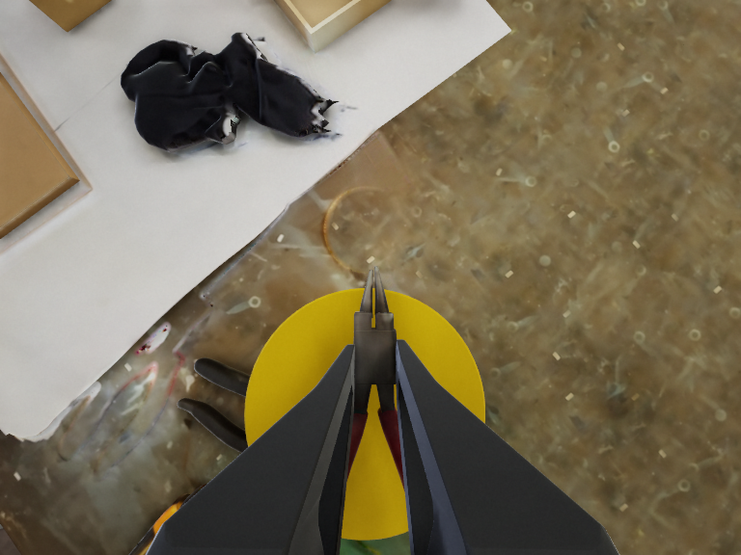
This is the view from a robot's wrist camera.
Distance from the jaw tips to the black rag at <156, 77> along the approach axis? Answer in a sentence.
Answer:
The forward offset of the black rag at <156, 77> from the gripper's fingertips along the gripper's axis is 9.0 in.
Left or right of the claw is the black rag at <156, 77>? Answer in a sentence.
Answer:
Measured against the claw, the black rag at <156, 77> lies left.
